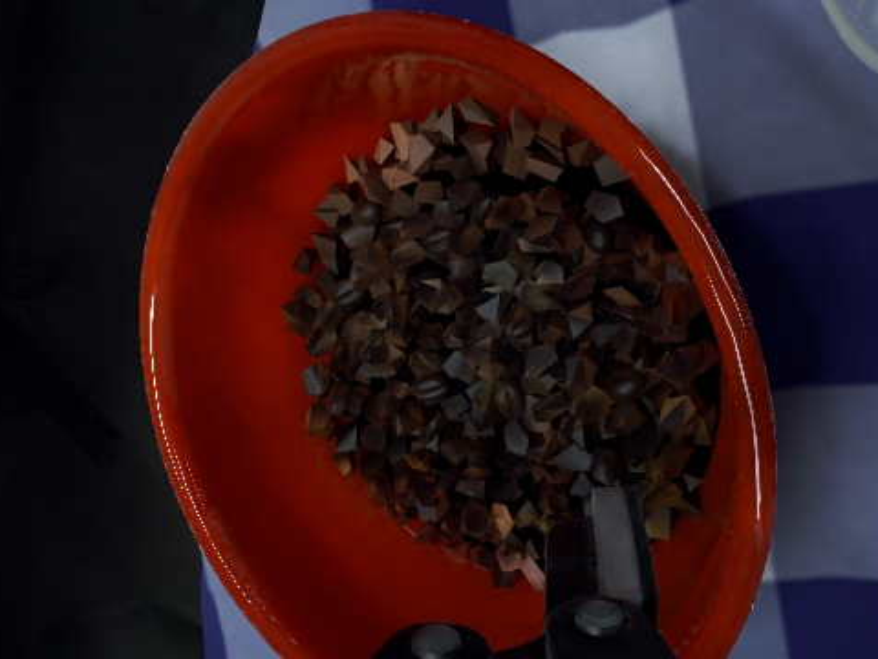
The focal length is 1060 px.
The coffee bean at (626, 381) is located 69 mm from the end effector's fingertips.
The lateral offset of the small dark brown chunks at (483, 504) from the gripper fingertips is 48 mm left.
The lateral move that lines the hand up with pixel (289, 465) is 102 mm left.
To be level with the small dark brown chunks at (483, 504), the gripper must still advance 92 mm.
Counting only the direction the gripper points, pixel (282, 13) is ahead of the jaw tips by 148 mm.
